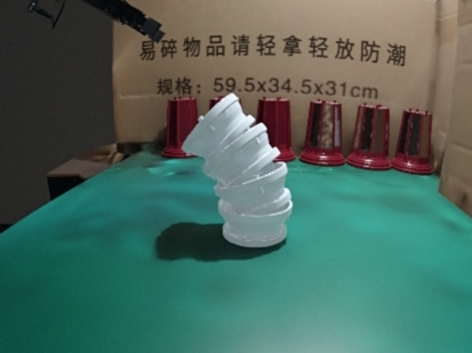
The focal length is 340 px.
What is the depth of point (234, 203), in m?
0.25
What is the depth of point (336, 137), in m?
0.51
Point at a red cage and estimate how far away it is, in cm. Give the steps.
Pixel: (316, 146)
Endpoints: (320, 166), (329, 102)
Apparent size = sqrt((329 - 320)^2 + (166 - 102)^2) = 65 px
Real size: about 10.0 cm
Depth = focal length * real size / apparent size = 340 * 10.0 / 65 = 52.3 cm
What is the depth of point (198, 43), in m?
0.52
